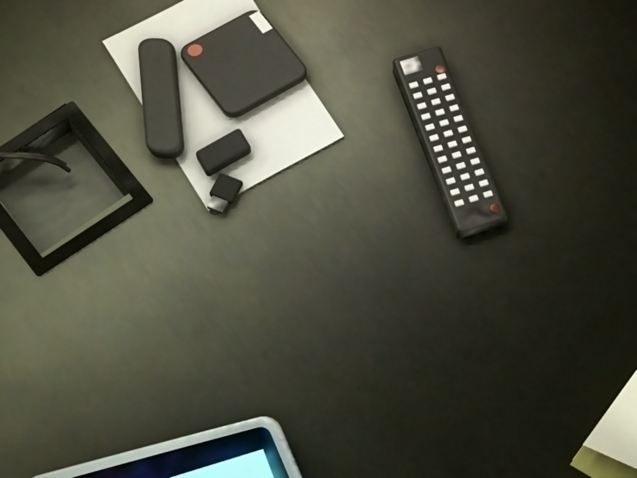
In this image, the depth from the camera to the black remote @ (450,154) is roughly 1.31 m.
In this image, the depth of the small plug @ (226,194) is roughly 1.32 m.
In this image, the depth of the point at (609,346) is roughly 1.26 m.
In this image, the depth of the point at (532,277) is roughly 1.29 m.
